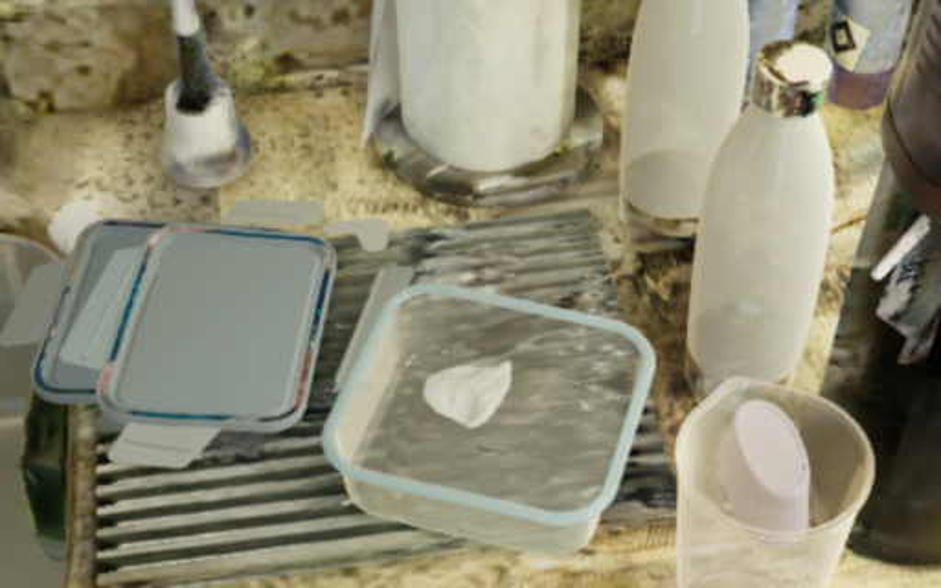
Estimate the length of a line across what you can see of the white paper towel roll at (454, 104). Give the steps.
Actual span ≈ 19.5 cm
Edges: (366, 104), (597, 104)
Apparent span = 597 − 366 = 231 px
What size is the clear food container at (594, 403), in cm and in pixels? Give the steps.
Actual span ≈ 18.7 cm
Edges: (345, 380), (630, 452)
Apparent span = √((630 − 345)² + (452 − 380)²) = 294 px
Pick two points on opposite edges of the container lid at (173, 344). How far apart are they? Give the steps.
Actual span ≈ 17.3 cm
Edges: (68, 336), (316, 357)
Apparent span = √((316 − 68)² + (357 − 336)²) = 249 px
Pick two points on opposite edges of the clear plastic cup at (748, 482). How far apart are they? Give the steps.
Actual span ≈ 10.1 cm
Edges: (678, 482), (872, 482)
Apparent span = 872 − 678 = 194 px
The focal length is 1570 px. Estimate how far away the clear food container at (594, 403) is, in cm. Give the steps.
Depth = focal length × actual span ÷ apparent span = 1570 × 18.7 ÷ 294 = 99.9 cm
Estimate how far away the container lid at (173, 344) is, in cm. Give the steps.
Depth = focal length × actual span ÷ apparent span = 1570 × 17.3 ÷ 249 = 109.1 cm
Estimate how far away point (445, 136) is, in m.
1.209
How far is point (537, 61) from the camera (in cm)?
115.8
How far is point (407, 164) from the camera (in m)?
1.237
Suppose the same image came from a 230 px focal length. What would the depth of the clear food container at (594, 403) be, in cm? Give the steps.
Depth = focal length × actual span ÷ apparent span = 230 × 18.7 ÷ 294 = 14.6 cm
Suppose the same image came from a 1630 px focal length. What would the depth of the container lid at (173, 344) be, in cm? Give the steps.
Depth = focal length × actual span ÷ apparent span = 1630 × 17.3 ÷ 249 = 113.2 cm
